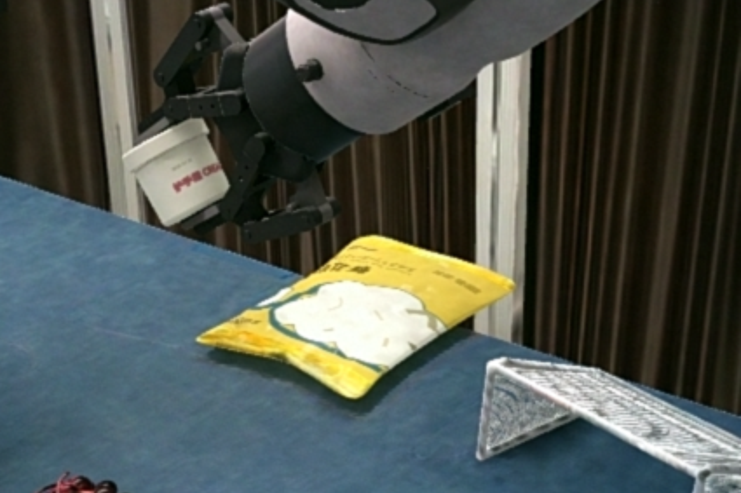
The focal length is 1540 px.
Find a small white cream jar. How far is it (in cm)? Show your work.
Position in the image: (173, 195)
Endpoints: (148, 198), (219, 162)
Size in pixels = √((219 − 148)² + (198 − 162)²) = 80 px
Physical size ≈ 4.7 cm
Depth = focal length × physical size / size in pixels = 1540 × 4.7 / 80 = 90.5 cm
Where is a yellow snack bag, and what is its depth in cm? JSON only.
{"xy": [353, 312], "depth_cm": 129.2}
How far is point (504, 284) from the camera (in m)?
1.36
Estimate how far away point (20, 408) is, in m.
1.25
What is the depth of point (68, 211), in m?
1.61
